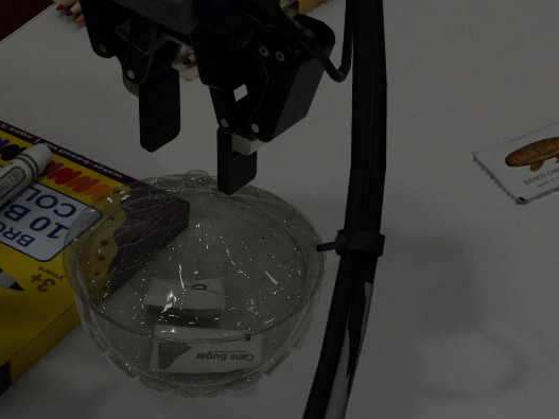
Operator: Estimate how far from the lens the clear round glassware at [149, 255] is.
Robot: roughly 1.33 metres
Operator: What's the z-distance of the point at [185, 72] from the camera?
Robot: roughly 1.57 metres
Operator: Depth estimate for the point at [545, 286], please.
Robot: roughly 1.43 metres
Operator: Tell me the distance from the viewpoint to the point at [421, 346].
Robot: roughly 1.40 metres
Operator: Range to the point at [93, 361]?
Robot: roughly 1.38 metres
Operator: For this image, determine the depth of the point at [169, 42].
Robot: roughly 1.30 metres
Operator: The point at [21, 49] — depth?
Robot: roughly 1.59 metres
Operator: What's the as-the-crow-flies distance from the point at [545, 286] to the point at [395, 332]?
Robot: roughly 0.09 metres
